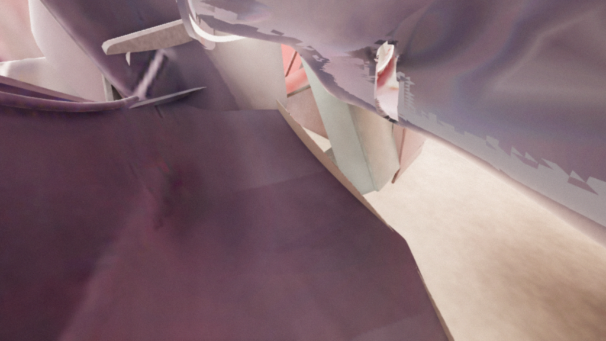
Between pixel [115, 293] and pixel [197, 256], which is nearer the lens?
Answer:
pixel [115, 293]
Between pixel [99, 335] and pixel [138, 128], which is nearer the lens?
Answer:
pixel [99, 335]
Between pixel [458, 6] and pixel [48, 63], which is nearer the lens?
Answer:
pixel [458, 6]
